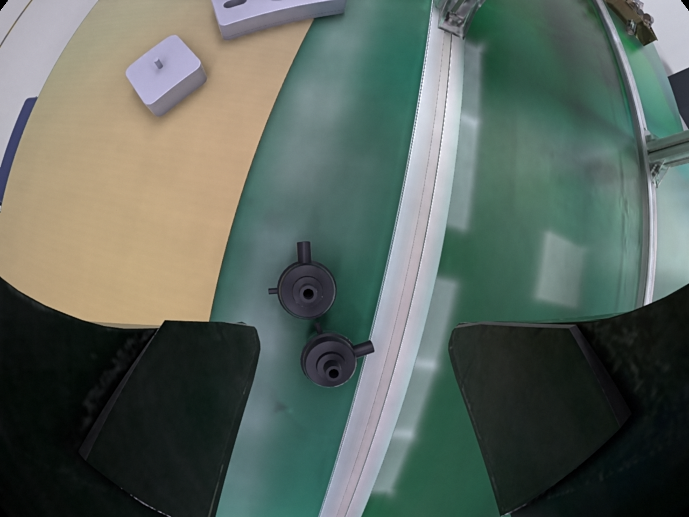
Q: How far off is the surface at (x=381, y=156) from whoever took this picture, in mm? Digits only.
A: 209
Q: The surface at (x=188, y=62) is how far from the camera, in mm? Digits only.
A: 161
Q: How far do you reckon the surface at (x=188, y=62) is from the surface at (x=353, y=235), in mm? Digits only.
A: 183
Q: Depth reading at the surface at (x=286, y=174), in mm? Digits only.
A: 198
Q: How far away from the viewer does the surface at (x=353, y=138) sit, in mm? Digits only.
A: 206
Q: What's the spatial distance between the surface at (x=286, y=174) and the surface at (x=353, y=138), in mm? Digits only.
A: 58
